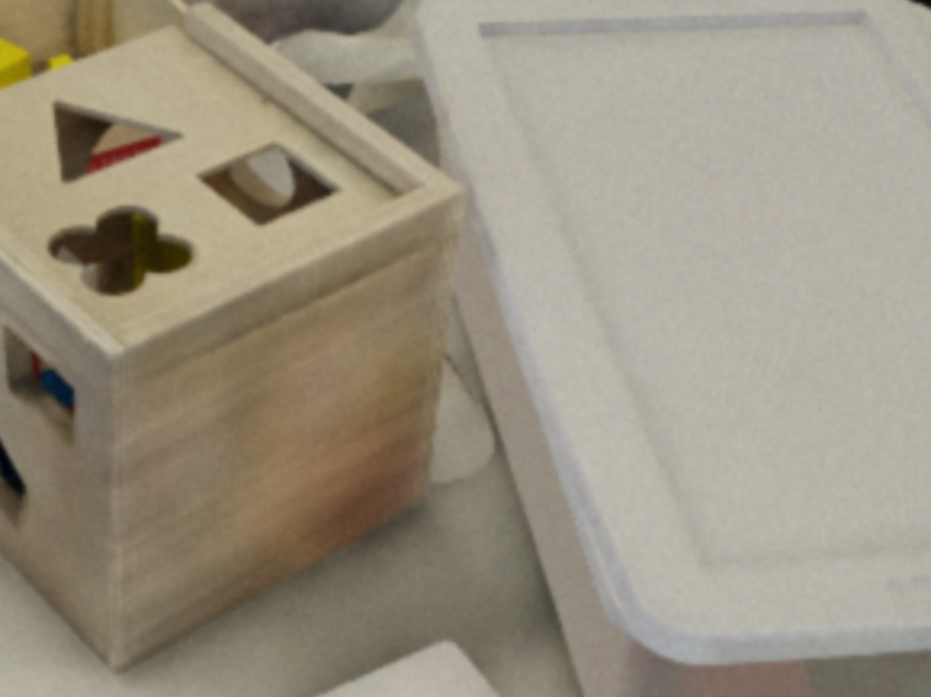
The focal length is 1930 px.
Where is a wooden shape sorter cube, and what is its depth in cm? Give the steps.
Location: (232, 486)
Endpoints: (86, 58), (280, 580)
Size in pixels = √((280 − 86)² + (580 − 58)²) = 557 px
Actual size ≈ 19.4 cm
Distance from the camera = focal length × actual size ÷ size in pixels = 1930 × 19.4 ÷ 557 = 67.2 cm
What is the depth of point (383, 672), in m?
0.62
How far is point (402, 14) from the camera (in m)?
0.87
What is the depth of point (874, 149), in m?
0.70
